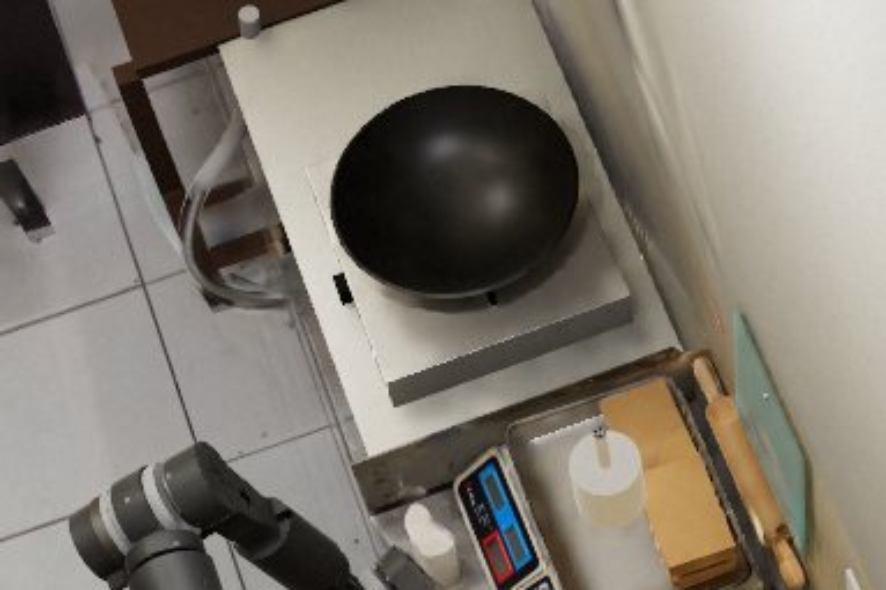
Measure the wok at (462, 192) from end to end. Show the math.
Real size: about 36.1 cm
Edge pixels: (331, 192), (577, 192)
Size in pixels = 577 - 331 = 246 px
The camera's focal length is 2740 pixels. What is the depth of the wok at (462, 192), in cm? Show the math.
Depth = focal length * real size / size in pixels = 2740 * 36.1 / 246 = 402.1 cm
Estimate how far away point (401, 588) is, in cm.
344.1
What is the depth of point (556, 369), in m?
4.05
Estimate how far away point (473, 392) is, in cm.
404.4
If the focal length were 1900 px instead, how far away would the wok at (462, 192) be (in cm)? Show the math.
Depth = focal length * real size / size in pixels = 1900 * 36.1 / 246 = 278.8 cm
